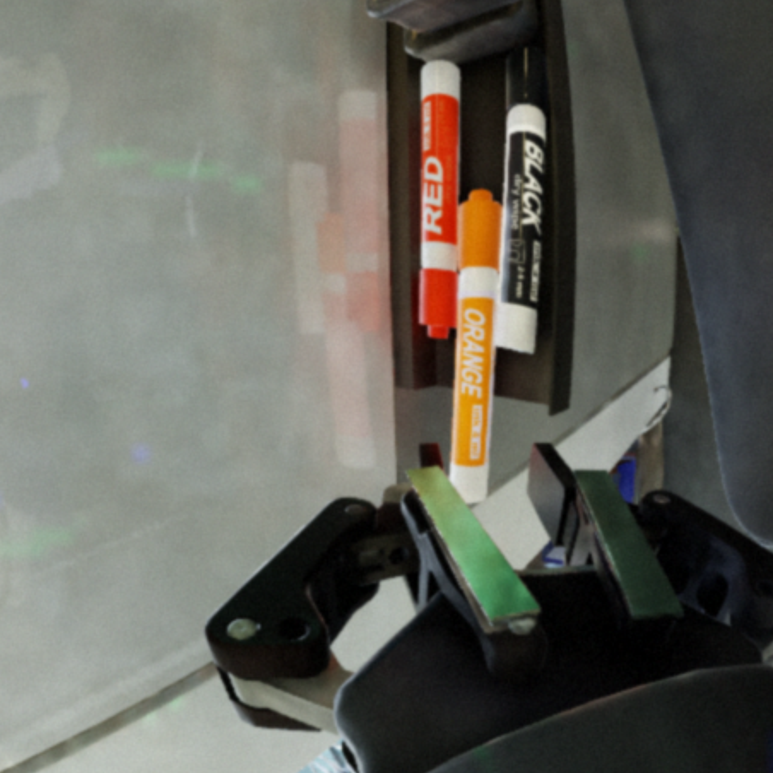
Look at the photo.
- the red marker at (440, 110) L/R of the gripper: left
- TCP lateral offset to the black marker at (527, 204) (mm): right: 14
- forward gap from fingertips along the tool axis to the orange marker at (476, 419) (mm): 24
- Vertical direction from the tool axis to the red marker at (440, 110) in wrist view: up
- the black marker at (527, 204) offset from the fingertips along pointing direction (mm): 12
- the surface at (654, 0) horizontal side vs hand: right
